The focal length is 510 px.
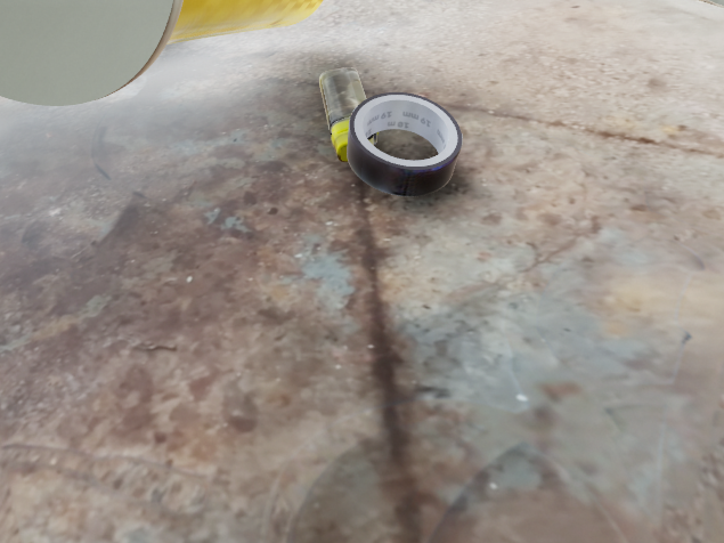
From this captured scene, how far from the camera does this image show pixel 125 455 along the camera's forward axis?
167mm

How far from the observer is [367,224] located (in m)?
0.234

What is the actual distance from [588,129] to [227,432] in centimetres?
23.5

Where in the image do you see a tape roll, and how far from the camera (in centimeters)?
[447,145], 23.6 centimeters

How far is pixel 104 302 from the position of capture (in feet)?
0.696

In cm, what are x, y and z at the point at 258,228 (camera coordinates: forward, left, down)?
(23.7, 4.8, -2.0)

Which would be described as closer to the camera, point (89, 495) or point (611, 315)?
point (89, 495)

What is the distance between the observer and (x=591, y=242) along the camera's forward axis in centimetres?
21.7

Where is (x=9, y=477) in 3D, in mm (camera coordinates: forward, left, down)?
(165, 114, 67)

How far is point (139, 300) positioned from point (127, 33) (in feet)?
0.372

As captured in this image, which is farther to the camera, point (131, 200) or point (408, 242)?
point (131, 200)

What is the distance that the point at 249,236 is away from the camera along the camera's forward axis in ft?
0.766

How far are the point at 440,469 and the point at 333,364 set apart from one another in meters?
0.052

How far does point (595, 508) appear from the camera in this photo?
0.485ft

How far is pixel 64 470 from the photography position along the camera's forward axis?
165 millimetres

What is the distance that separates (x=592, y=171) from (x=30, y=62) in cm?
23.1

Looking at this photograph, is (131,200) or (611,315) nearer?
(611,315)

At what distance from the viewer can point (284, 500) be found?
15.4 centimetres
